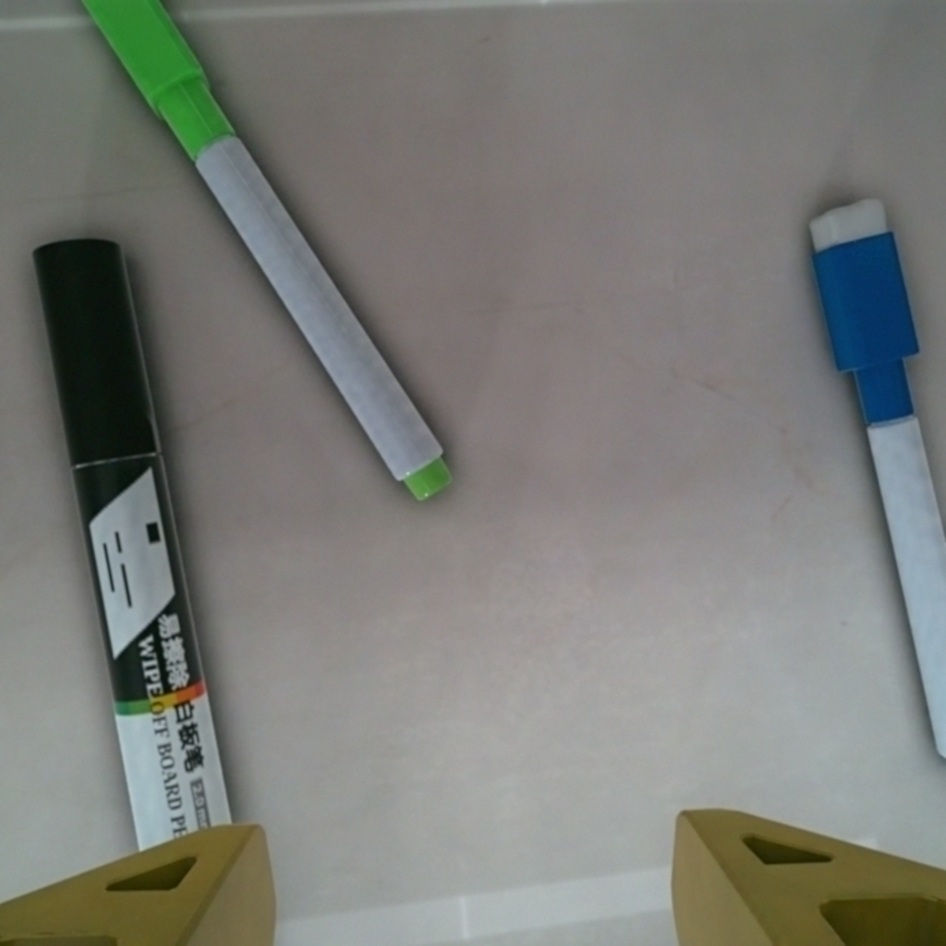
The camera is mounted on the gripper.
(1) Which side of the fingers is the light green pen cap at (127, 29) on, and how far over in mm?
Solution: Left: 58 mm.
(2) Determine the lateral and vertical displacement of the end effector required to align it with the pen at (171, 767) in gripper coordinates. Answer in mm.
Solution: Left: 51 mm / down: 36 mm.
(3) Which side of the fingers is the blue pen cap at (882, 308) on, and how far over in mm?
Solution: Right: 79 mm.
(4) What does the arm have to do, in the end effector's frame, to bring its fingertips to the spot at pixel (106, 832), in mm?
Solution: Left: 68 mm / down: 58 mm / forward: 62 mm.
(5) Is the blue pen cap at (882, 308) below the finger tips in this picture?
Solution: No.
